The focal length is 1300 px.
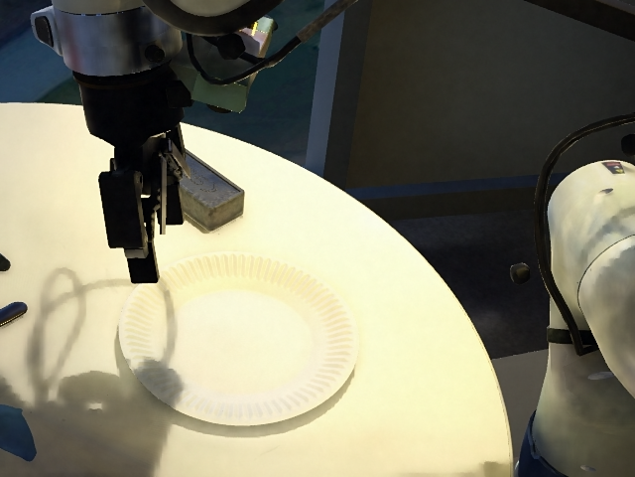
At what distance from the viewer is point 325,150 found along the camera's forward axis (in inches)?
117.40

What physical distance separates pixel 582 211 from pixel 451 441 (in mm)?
239

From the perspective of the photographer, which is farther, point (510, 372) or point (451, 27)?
point (451, 27)

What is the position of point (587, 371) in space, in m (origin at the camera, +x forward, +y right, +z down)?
(1.117, 0.233, 0.114)

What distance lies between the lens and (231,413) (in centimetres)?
113.9

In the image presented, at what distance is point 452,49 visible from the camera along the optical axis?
293.2 cm

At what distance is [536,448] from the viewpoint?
1.18 metres

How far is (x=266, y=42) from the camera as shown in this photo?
98.3 cm

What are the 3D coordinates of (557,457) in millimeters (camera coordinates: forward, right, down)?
(1154, 213, 195)

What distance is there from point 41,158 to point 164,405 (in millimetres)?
386

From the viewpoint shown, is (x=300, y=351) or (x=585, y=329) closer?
(x=585, y=329)

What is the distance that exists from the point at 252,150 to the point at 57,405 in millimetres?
432

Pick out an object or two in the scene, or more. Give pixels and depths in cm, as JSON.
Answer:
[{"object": "white plate", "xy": [218, 314], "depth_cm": 124.7}, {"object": "black knife", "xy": [14, 314], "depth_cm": 121.7}]

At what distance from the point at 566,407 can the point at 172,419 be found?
344 millimetres

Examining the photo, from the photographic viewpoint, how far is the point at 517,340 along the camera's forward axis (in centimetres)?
288.0

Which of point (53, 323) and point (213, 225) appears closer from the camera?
point (53, 323)

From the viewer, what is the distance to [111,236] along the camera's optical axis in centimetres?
95.1

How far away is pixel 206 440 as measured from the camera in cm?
112.7
